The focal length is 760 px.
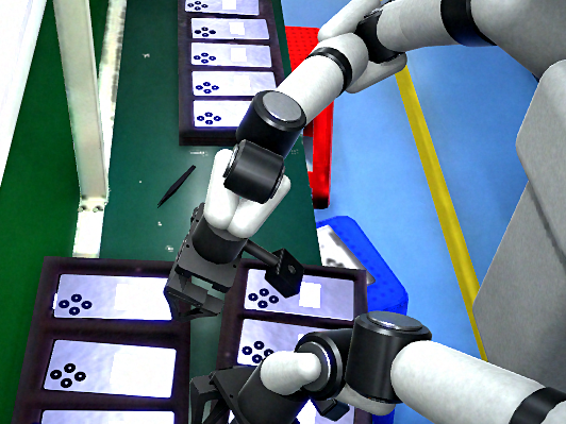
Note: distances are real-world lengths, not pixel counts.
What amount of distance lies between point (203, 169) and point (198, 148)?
0.056 metres

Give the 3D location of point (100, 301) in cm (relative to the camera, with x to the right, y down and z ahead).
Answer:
(-25.4, 12.4, 106.6)

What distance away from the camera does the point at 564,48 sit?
781 mm

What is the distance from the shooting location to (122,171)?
1.290 metres

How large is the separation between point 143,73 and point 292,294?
2.520 feet

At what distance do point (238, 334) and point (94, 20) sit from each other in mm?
860

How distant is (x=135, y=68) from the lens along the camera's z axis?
1494mm

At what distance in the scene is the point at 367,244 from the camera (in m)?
1.600

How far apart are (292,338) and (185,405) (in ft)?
0.576

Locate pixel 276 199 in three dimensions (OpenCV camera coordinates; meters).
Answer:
(-0.007, -0.014, 0.813)

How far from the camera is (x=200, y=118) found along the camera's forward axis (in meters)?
1.372

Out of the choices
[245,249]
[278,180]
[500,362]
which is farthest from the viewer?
[500,362]

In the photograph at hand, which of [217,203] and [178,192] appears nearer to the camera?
[217,203]

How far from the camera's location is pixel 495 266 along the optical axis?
0.945 meters

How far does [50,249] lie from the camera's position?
1163 mm

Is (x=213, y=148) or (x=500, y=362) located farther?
(x=213, y=148)

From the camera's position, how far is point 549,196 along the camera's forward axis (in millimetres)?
741
